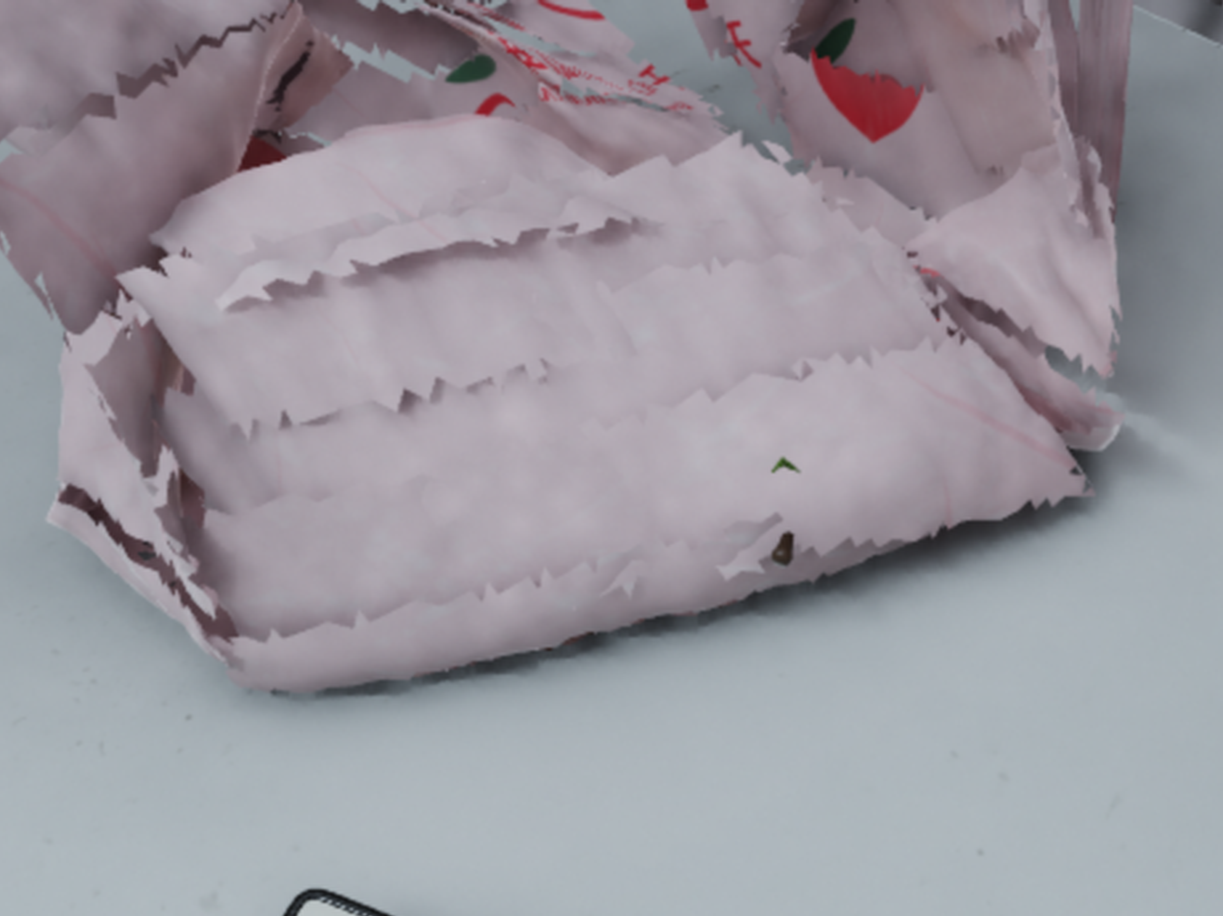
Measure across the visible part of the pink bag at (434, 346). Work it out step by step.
True size ~ 29.2 cm
Opposite edges: (63, 346), (1108, 346)
Apparent size = 1108 - 63 = 1045 px
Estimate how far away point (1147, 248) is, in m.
0.599
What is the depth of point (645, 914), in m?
0.412
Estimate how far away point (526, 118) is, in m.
0.598
